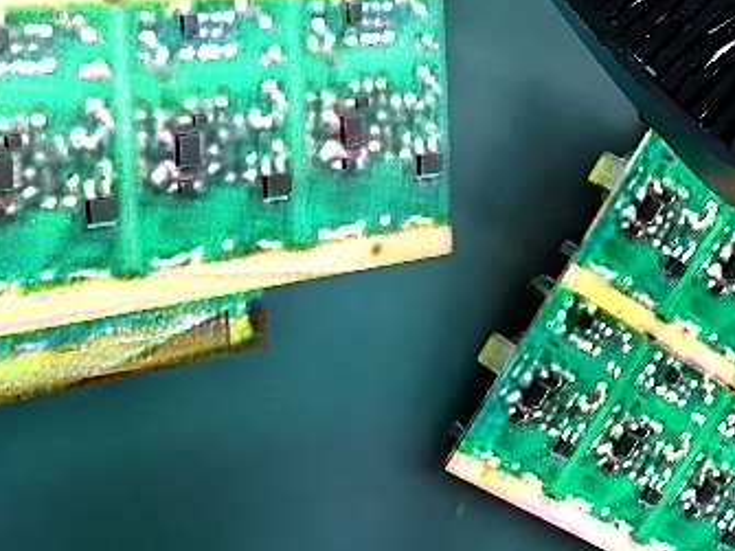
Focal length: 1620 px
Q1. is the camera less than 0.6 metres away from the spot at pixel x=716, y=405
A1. yes

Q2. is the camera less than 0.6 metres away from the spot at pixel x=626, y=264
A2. yes

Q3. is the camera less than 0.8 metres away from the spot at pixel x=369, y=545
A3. yes

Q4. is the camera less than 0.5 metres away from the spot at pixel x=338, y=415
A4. yes

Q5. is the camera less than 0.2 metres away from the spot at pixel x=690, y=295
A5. no

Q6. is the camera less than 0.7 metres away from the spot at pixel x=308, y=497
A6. yes

